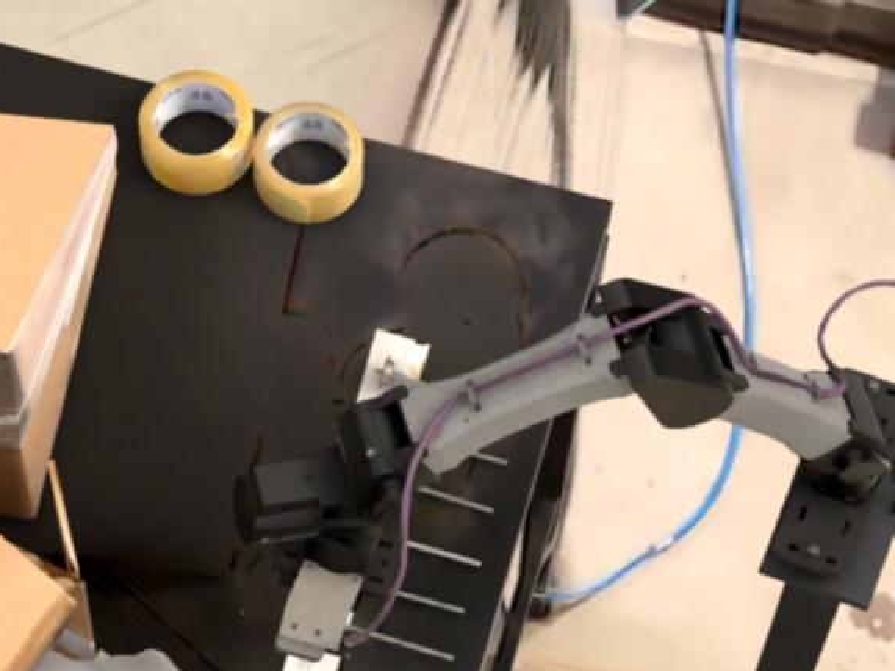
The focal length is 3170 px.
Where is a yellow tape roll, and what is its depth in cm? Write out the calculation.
Location: (312, 200)
Edges: (308, 102), (308, 223)
Size in pixels = 223 - 102 = 121 px
Actual size ≈ 11.4 cm
Distance from the camera = focal length * actual size / size in pixels = 3170 * 11.4 / 121 = 298.7 cm
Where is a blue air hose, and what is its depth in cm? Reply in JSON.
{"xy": [748, 269], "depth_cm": 398.2}
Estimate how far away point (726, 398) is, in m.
2.523
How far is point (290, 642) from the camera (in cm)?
262.8
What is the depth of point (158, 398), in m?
2.900
